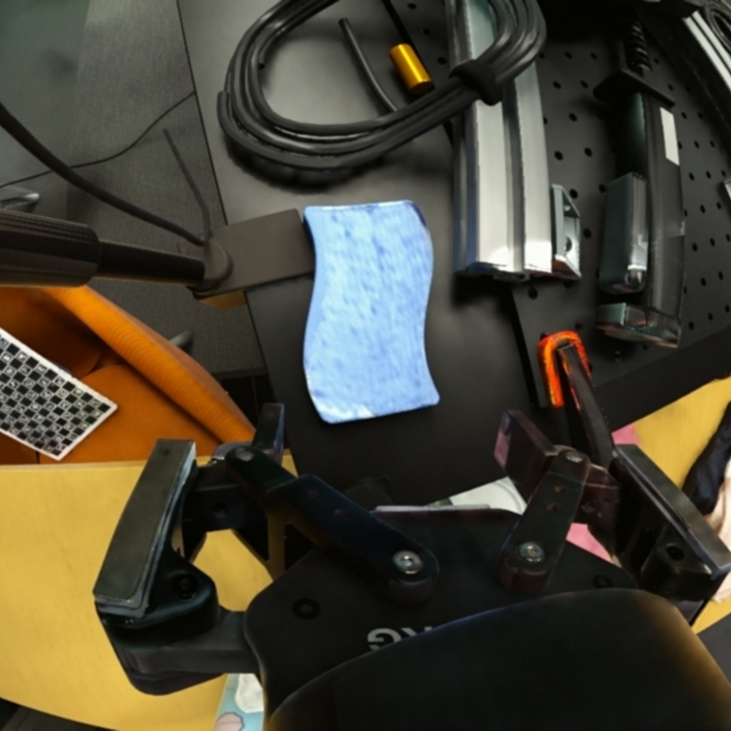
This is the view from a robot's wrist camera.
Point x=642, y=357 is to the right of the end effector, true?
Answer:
Yep.
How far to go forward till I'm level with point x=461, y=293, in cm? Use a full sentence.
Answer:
Along the gripper's pointing direction, point x=461, y=293 lies ahead of the fingertips by 7.1 cm.
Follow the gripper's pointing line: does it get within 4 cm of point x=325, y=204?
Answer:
Nope.
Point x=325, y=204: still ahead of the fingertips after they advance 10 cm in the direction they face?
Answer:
Nope.
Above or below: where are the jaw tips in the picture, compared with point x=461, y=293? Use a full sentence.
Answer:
The jaw tips appear below point x=461, y=293 in the picture.
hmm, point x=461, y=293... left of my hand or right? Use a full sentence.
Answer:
From the hand's current position, point x=461, y=293 is to the right.
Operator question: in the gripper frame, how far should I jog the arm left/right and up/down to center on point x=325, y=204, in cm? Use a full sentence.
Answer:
The alignment correction needed for point x=325, y=204 in gripper coordinates is 2.7 cm to the left and 9.0 cm up.
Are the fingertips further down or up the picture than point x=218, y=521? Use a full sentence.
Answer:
The fingertips are further up in the picture.
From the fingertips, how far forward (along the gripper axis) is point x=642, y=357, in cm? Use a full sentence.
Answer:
Only counting the approach direction, point x=642, y=357 is forward of the fingertip plane by 4.9 cm.
